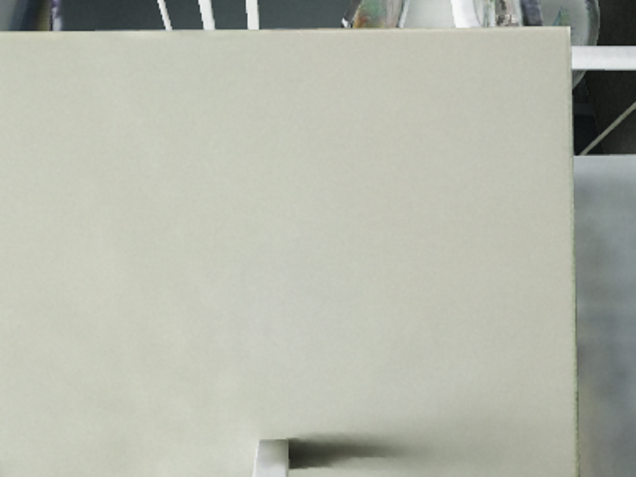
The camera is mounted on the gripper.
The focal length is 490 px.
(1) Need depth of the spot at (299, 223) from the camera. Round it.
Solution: 6 inches
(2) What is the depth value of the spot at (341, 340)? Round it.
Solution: 6 inches
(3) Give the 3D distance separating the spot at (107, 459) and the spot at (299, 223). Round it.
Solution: 4 inches
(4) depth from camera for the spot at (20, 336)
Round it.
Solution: 6 inches
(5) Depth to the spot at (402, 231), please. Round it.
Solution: 6 inches
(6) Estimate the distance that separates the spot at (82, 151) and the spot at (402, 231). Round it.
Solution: 4 inches
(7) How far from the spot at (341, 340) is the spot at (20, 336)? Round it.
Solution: 4 inches
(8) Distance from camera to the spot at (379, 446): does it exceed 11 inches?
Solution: nope
